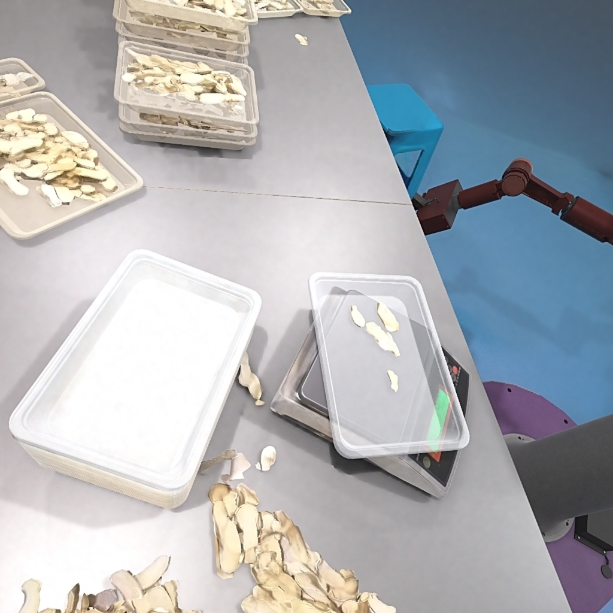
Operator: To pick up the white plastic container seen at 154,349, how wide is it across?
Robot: 0.163 metres.
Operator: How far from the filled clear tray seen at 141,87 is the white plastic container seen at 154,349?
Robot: 0.494 metres.
